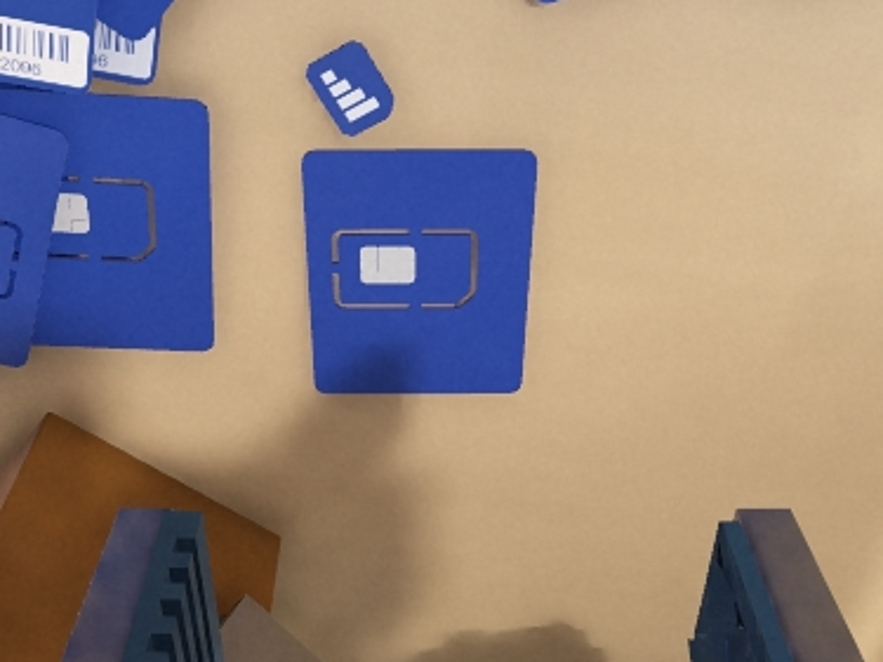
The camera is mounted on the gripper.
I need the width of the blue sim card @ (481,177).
43 mm

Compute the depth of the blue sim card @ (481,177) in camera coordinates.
188 mm

